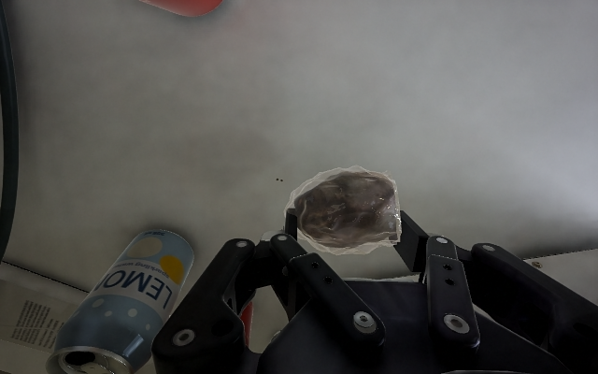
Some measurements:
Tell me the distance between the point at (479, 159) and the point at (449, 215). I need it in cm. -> 6.7
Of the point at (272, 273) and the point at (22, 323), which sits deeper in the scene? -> point at (22, 323)
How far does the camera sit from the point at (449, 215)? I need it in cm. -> 27.6
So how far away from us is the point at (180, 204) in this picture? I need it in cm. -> 25.4
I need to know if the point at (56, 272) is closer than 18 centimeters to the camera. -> no
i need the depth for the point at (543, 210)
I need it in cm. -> 27.9
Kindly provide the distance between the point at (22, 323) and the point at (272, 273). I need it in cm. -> 38.5
